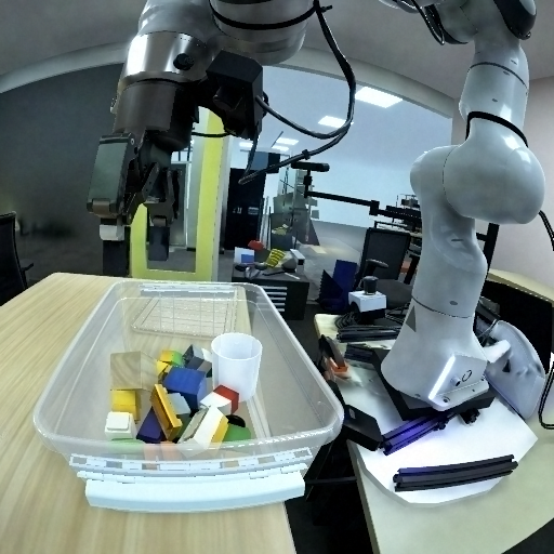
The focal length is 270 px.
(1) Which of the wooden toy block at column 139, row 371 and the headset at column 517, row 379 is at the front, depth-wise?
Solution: wooden toy block
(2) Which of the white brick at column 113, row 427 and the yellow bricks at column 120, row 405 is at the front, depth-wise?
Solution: white brick
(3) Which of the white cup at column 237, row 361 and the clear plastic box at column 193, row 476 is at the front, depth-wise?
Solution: clear plastic box
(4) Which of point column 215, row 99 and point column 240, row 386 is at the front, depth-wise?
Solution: point column 215, row 99
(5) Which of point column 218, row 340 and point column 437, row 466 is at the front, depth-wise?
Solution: point column 437, row 466
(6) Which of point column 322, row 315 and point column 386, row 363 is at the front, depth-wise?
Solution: point column 386, row 363
